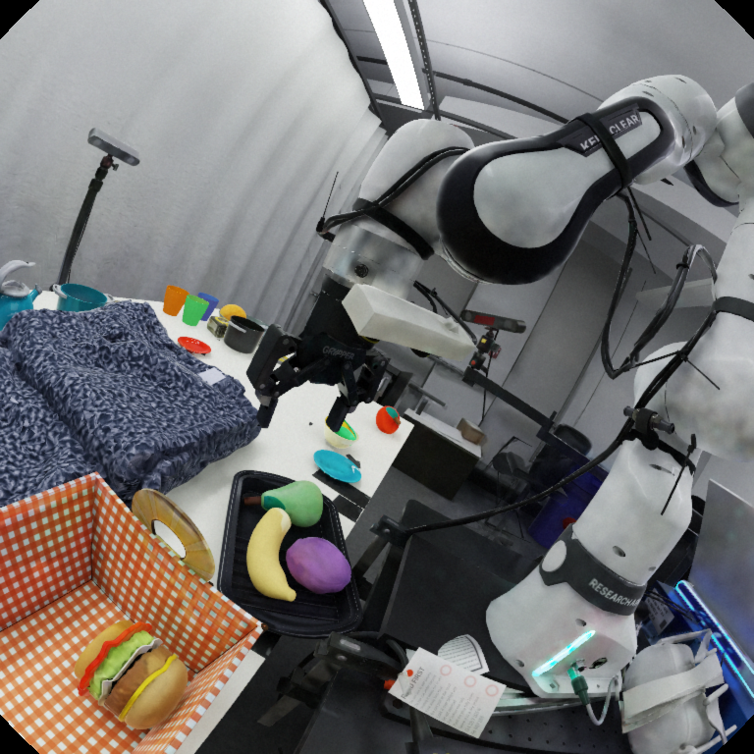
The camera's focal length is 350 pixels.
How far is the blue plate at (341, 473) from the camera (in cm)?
64.2
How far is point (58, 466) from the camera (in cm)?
23.3
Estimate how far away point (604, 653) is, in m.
0.227
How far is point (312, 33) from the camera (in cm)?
111.9
